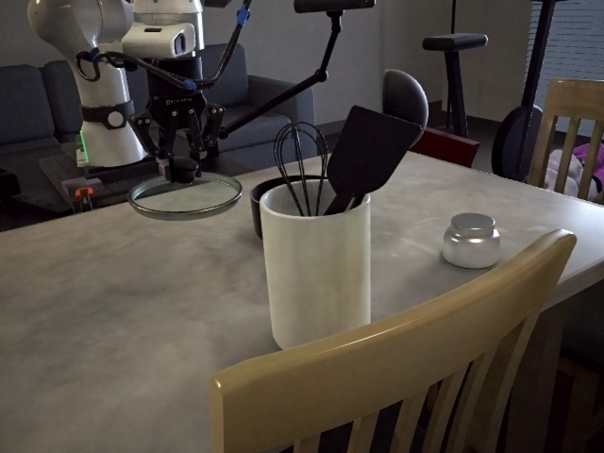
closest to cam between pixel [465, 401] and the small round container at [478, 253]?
Pixel [465, 401].
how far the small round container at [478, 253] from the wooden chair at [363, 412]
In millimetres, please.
391 millimeters.
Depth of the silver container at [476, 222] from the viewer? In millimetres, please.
792 millimeters.
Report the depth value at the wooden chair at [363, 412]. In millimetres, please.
465 millimeters.
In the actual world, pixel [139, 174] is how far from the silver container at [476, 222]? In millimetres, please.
832 millimeters.
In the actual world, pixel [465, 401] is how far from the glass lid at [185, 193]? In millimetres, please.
455 millimeters.
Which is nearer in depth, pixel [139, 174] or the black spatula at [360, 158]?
The black spatula at [360, 158].
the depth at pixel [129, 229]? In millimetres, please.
1004 millimeters.
